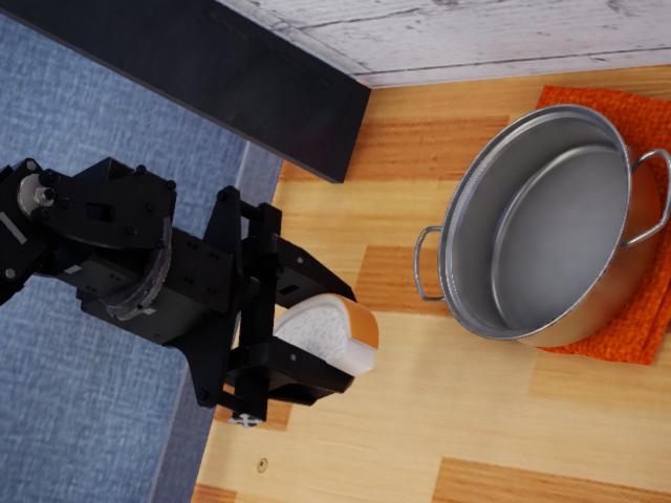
(1) What depth does the camera see the spot at (559, 165) at in centimetres? Just the number.
Solution: 77.0
(2) How far away does the silver metal pot at pixel (512, 265) sit from the point where this was shot in centimetres? Just the number.
Solution: 76.9
(3) How far away does the spot at (339, 162) sit from the point where this was shot in centimetres? Just the number.
Solution: 89.3
(4) Based on this photo, what's the distance between the silver metal pot at pixel (512, 265) and the spot at (15, 477) in centimetres? Just the number.
Solution: 25.9
(5) At what distance from the camera does the spot at (219, 348) appear in centimetres? Just the number.
Solution: 71.0
